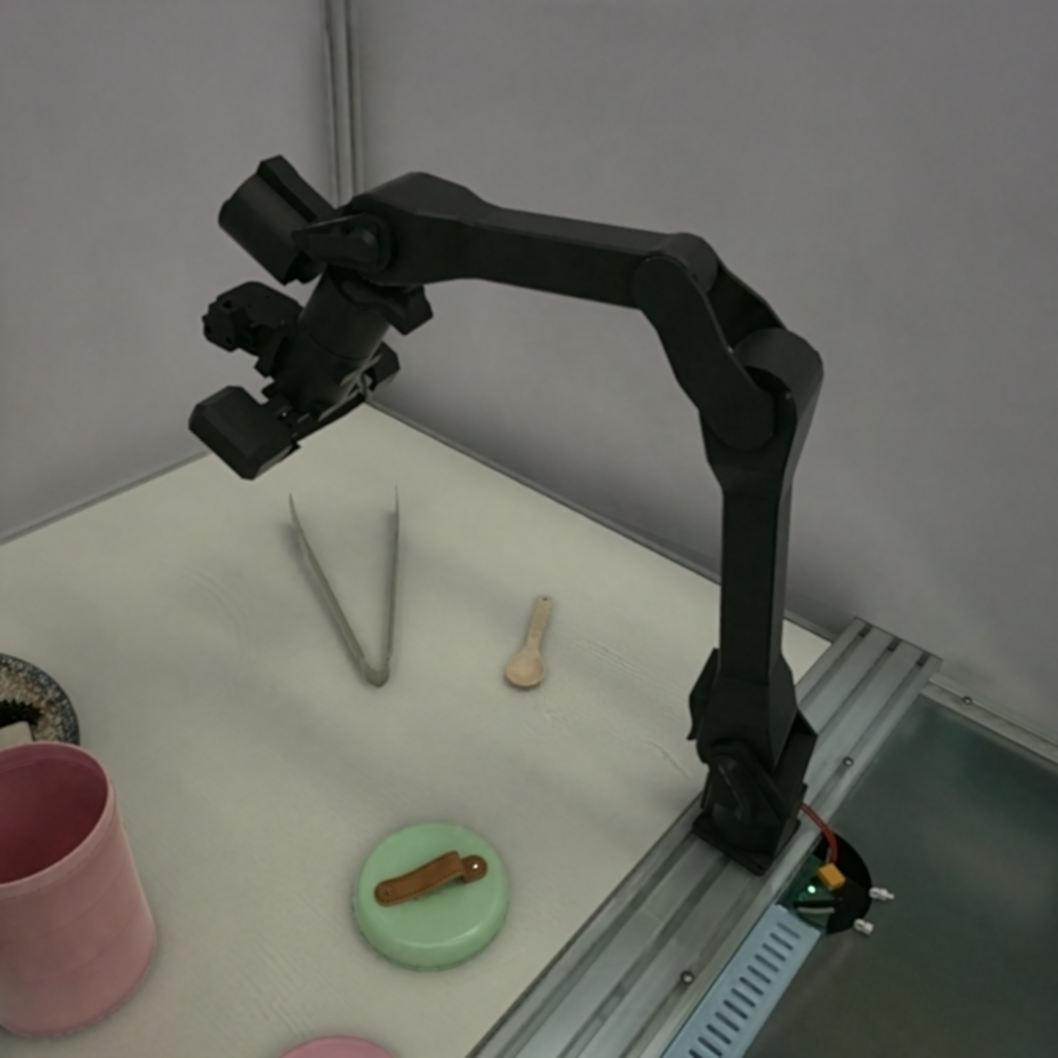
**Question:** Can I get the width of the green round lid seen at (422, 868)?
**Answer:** 11.0 cm

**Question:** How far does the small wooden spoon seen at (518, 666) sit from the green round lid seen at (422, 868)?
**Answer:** 24.7 cm

